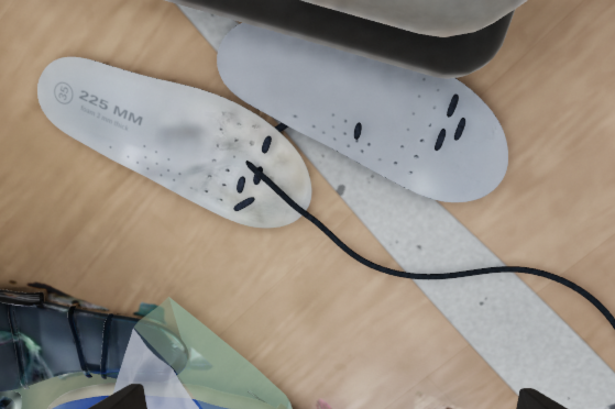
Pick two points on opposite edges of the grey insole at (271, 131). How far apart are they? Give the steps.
True span: about 34.7 cm
Endpoints: (42, 71), (493, 189)
Span in pixels = sqrt((493 - 42)^2 + (189 - 71)^2) = 466 px
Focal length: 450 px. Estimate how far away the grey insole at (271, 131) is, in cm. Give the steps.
Distance = focal length * true span / span in pixels = 450 * 34.7 / 466 = 33.5 cm
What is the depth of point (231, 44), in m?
0.322
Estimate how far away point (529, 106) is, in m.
0.317
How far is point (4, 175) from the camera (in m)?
0.368
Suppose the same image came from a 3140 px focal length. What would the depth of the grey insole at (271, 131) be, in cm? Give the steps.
Distance = focal length * true span / span in pixels = 3140 * 34.7 / 466 = 233.8 cm
